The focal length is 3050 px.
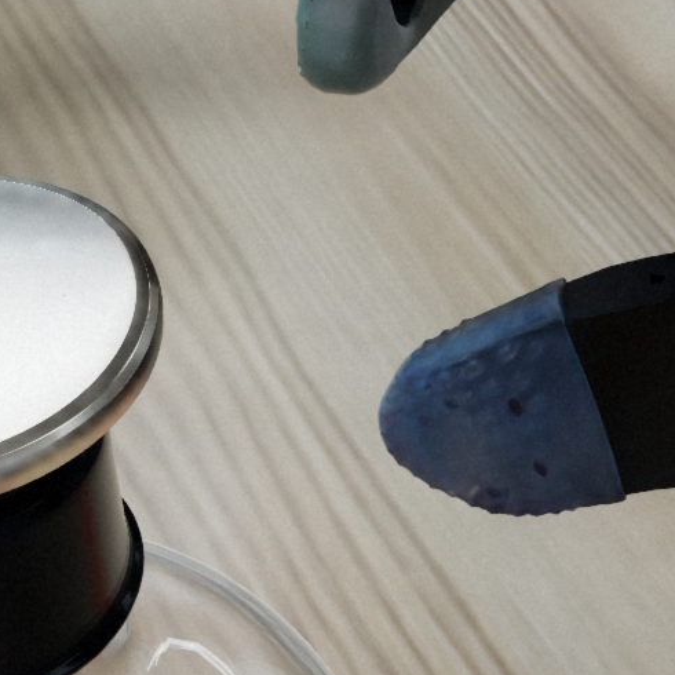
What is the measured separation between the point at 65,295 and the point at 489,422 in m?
0.067

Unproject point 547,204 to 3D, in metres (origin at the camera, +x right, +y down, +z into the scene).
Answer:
(0.038, -0.024, 0.555)

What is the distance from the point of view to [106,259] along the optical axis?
325 mm

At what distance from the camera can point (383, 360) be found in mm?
530

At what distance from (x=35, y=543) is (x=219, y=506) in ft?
0.614

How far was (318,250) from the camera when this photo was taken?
0.552 metres

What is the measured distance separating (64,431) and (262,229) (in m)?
0.252

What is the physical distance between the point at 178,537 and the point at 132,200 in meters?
0.085

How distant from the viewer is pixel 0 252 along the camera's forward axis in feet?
1.073

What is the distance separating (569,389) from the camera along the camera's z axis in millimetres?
364

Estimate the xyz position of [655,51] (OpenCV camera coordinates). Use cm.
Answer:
(6.1, -5.5, 58.3)

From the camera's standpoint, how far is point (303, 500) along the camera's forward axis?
1.668 feet

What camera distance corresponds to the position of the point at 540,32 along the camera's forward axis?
1.935ft

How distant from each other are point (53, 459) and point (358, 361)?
226mm

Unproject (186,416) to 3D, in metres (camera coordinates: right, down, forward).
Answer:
(-0.026, 0.014, 0.525)

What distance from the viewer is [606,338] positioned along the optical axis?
1.182ft

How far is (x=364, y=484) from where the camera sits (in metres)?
0.510
